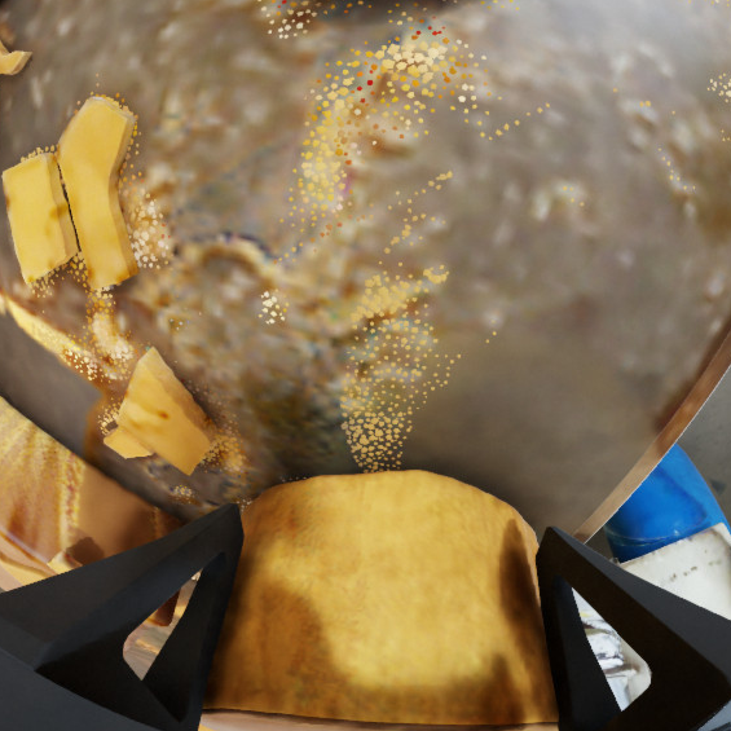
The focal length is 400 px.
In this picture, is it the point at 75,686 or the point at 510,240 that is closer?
the point at 75,686

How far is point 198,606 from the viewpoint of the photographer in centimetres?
8.6

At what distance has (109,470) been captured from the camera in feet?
0.47

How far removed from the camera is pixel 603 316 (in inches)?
3.70

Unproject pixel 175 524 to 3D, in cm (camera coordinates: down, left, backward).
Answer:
(6.6, 8.3, -15.0)

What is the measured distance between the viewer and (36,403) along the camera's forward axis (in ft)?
0.43

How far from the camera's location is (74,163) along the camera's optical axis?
79mm

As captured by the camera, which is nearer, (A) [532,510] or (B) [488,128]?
(B) [488,128]

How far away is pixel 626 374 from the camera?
0.10 m

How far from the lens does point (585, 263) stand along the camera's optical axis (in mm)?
88

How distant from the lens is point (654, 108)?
0.211 feet

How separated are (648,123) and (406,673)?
0.452 ft

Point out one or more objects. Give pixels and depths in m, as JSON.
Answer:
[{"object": "bent golden-yellow chunk", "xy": [104, 148], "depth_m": 0.077}, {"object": "small golden-yellow block", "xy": [35, 234], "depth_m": 0.089}, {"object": "golden-yellow angular chunk", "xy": [155, 421], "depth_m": 0.115}]

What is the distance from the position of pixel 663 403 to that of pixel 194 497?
0.577 feet

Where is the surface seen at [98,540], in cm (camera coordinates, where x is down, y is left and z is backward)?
(6.4, 10.6, -12.3)

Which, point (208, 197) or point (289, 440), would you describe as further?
point (289, 440)

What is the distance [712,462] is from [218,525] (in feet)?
5.76

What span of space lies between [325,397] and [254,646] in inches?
2.79
